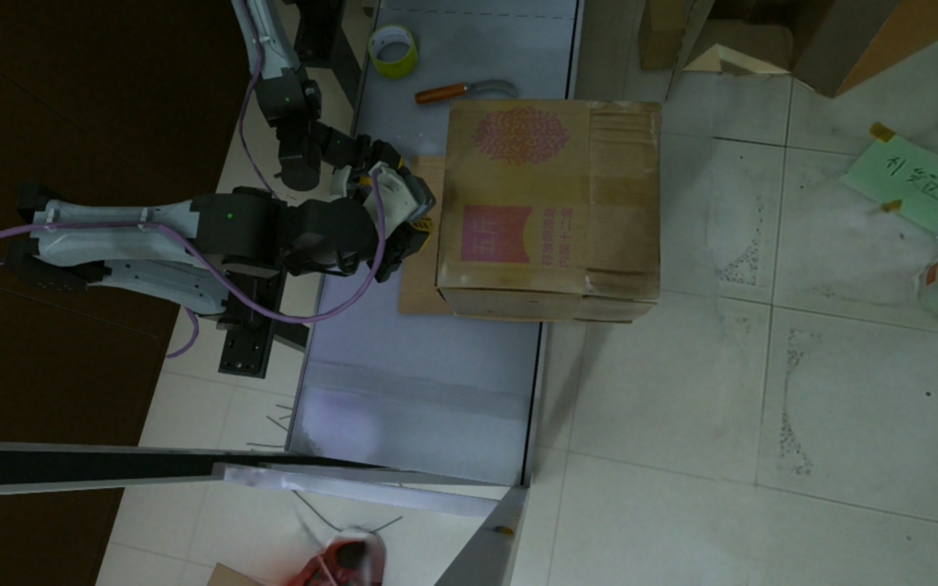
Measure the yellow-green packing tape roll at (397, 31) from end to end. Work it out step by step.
True size ≈ 9.6 cm
Endpoints: (384, 25), (401, 76)
Size in pixels = √((401 − 384)² + (76 − 25)²) = 54 px
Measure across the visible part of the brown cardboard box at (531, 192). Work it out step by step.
True size ≈ 34.0 cm
Endpoints: (529, 321), (534, 98)
Size in pixels = √((534 − 529)² + (321 − 98)²) = 223 px
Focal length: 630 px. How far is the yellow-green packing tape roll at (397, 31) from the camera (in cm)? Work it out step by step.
Distance = focal length × true size ÷ size in pixels = 630 × 9.6 ÷ 54 = 112.0 cm
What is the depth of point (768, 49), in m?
1.975
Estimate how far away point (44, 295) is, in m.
1.420
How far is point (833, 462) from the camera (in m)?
1.664
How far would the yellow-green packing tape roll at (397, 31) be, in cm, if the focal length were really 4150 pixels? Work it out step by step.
Distance = focal length × true size ÷ size in pixels = 4150 × 9.6 ÷ 54 = 737.8 cm
